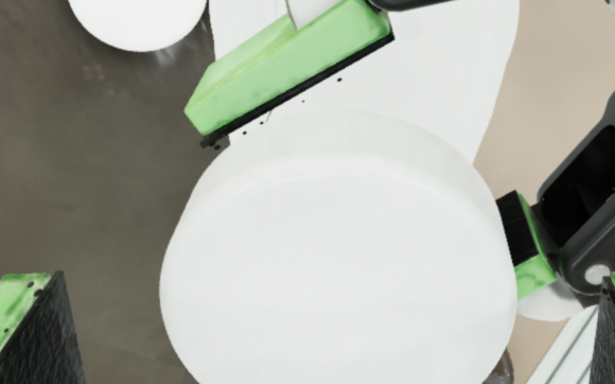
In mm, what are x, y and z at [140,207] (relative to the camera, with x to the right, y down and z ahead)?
(-70, 5, 309)

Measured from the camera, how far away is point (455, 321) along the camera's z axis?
0.10 m

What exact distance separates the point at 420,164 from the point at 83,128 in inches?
8.99

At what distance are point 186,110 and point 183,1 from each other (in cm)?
17.6

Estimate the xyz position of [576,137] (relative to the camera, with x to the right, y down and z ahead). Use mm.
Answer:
(153, -30, 380)

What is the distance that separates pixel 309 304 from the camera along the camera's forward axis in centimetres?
10.4

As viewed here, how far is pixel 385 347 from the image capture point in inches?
4.22

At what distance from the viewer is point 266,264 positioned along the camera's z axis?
0.332 ft

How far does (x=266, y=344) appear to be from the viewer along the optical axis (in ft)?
0.36

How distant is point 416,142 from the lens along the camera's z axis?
0.325 ft

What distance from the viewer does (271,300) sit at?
4.11 inches

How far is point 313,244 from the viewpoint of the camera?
0.323 feet

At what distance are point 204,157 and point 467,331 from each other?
0.730 ft

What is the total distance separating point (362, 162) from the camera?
9.2 centimetres

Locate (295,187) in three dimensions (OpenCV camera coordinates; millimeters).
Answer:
(-1, -1, 94)
